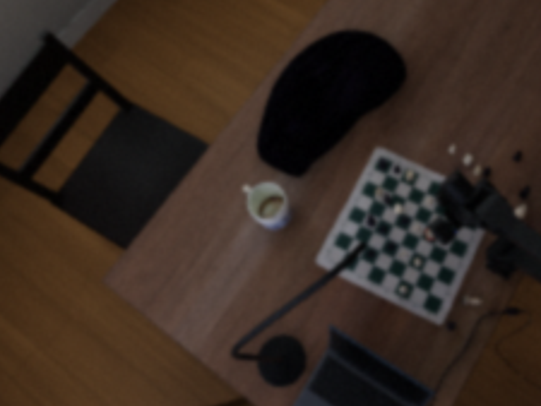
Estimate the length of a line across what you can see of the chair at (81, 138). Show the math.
Actual span ≈ 41.6 cm
Edges: (41, 196), (117, 89)
Apparent span = sqrt((117 - 41)^2 + (196 - 89)^2) = 131 px
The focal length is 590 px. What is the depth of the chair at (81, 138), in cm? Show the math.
Depth = focal length * actual span / apparent span = 590 * 41.6 / 131 = 187.4 cm
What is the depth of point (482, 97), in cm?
164.2
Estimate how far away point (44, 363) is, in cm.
220.3
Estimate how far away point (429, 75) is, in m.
1.680
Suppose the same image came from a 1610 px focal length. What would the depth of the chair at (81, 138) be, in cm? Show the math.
Depth = focal length * actual span / apparent span = 1610 * 41.6 / 131 = 511.3 cm
